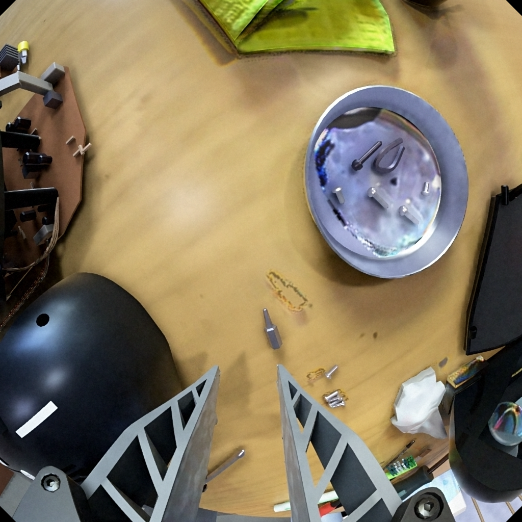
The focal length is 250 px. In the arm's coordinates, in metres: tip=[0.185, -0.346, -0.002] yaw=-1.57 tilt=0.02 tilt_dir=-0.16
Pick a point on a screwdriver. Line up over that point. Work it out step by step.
Screwdriver: at (412, 481)
Spot straight below the gripper: (252, 321)
Offset right in the image ≈ 0.202 m
Offset up in the image ≈ -0.259 m
Image right, in the arm's axes = (cos(yaw), sin(yaw)) = (cos(-1.57), sin(-1.57)) = (0.001, -1.000)
Image up, in the arm's axes = (-sin(yaw), cos(yaw)) = (1.000, 0.001)
Move = offset right × image right + offset up × image up = 0.202 × (0.001, -1.000) + (-0.259) × (1.000, 0.001) = (-0.259, -0.202) m
Target = tip + move = (0.185, -0.346) + (-0.259, -0.202) = (-0.074, -0.548) m
Distance to move = √((-0.259)² + (-0.202)²) = 0.328 m
Lined up before the move (within 0.02 m)? 0.328 ≥ 0.02, so no
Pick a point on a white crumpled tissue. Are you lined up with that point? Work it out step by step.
White crumpled tissue: at (418, 390)
Spot straight below the gripper: (252, 321)
Offset right in the image ≈ 0.122 m
Offset up in the image ≈ -0.064 m
Image right, in the arm's axes = (cos(yaw), sin(yaw)) = (cos(-1.57), sin(-1.57)) = (0.001, -1.000)
Image up, in the arm's axes = (-sin(yaw), cos(yaw)) = (1.000, 0.001)
Move = offset right × image right + offset up × image up = 0.122 × (0.001, -1.000) + (-0.064) × (1.000, 0.001) = (-0.064, -0.122) m
Target = tip + move = (0.185, -0.346) + (-0.064, -0.122) = (0.121, -0.468) m
Distance to move = √((-0.064)² + (-0.122)²) = 0.138 m
Lined up (within 0.02 m)? 0.138 ≥ 0.02, so no
